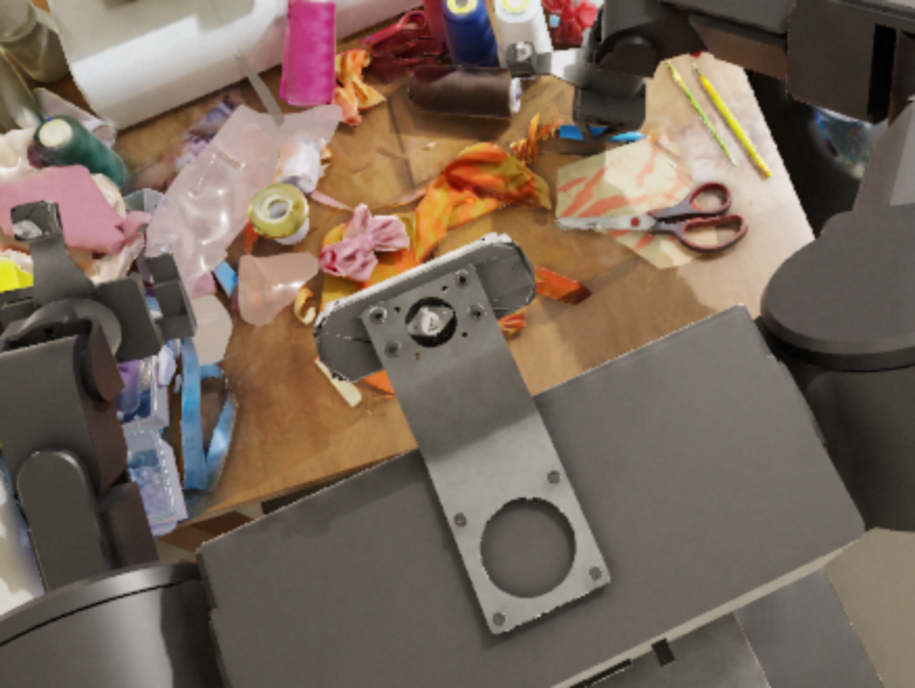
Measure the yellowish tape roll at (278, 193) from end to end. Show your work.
True size ≈ 5.7 cm
Edge pixels: (257, 231), (298, 190)
Size in pixels = √((298 - 257)² + (231 - 190)²) = 58 px
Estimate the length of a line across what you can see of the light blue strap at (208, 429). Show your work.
True size ≈ 12.0 cm
Edge pixels: (207, 363), (210, 490)
Size in pixels = √((210 - 207)² + (490 - 363)²) = 127 px
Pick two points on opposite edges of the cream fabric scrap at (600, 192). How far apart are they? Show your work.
True size ≈ 12.8 cm
Edge pixels: (555, 211), (670, 165)
Size in pixels = √((670 - 555)² + (211 - 165)²) = 124 px
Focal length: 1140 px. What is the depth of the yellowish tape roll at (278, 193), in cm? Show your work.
Depth = focal length × true size / size in pixels = 1140 × 5.7 / 58 = 112.0 cm
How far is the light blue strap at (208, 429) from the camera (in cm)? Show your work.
Depth = focal length × true size / size in pixels = 1140 × 12.0 / 127 = 107.7 cm
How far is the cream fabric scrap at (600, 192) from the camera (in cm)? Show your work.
Depth = focal length × true size / size in pixels = 1140 × 12.8 / 124 = 117.7 cm
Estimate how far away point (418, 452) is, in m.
0.492
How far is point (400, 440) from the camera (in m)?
1.087
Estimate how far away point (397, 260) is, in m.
1.154
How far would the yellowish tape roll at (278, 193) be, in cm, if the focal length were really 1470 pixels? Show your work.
Depth = focal length × true size / size in pixels = 1470 × 5.7 / 58 = 144.5 cm
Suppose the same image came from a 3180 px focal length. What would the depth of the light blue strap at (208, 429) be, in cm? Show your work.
Depth = focal length × true size / size in pixels = 3180 × 12.0 / 127 = 300.5 cm
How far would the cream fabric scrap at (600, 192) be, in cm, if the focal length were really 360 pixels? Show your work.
Depth = focal length × true size / size in pixels = 360 × 12.8 / 124 = 37.2 cm
